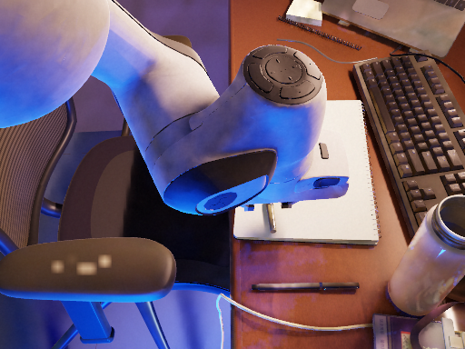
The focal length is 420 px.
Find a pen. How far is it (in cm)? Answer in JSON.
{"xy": [271, 213], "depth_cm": 64.3}
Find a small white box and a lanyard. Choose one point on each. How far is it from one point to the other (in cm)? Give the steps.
Small white box: pixel (301, 12), depth ~ 99.0 cm
Lanyard: pixel (413, 340), depth ~ 52.3 cm
Difference across the image ~ 59.3 cm
Depth difference = 99.0 - 52.3 = 46.7 cm
Total distance = sqrt(difference across the image**2 + depth difference**2) = sqrt(59.3**2 + 46.7**2) = 75.5 cm
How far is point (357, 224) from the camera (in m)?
0.629
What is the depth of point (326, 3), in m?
0.978
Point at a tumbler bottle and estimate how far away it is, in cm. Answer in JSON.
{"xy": [410, 291], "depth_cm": 51.3}
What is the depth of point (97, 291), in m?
0.670
